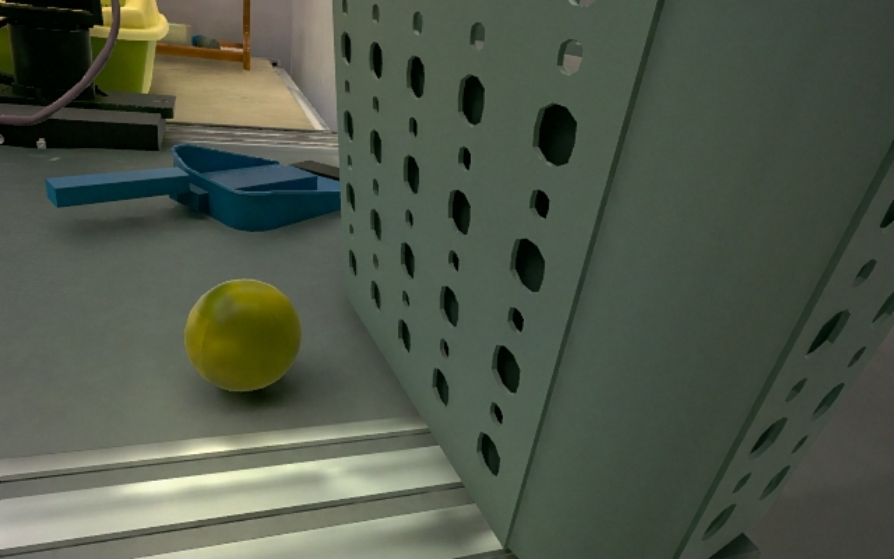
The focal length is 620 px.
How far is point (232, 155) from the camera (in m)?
0.511
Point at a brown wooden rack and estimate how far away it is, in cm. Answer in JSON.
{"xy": [221, 53], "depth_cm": 108.6}
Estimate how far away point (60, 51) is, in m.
0.538
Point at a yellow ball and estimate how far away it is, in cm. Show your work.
Pixel: (260, 322)
Endpoints: (184, 335), (301, 335)
Apparent size = 301 - 184 = 117 px
Physical size ≈ 4.2 cm
Distance from the camera = focal length * physical size / apparent size = 620 * 4.2 / 117 = 22.3 cm
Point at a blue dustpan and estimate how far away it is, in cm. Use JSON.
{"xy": [122, 186], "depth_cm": 37.4}
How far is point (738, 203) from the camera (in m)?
0.109
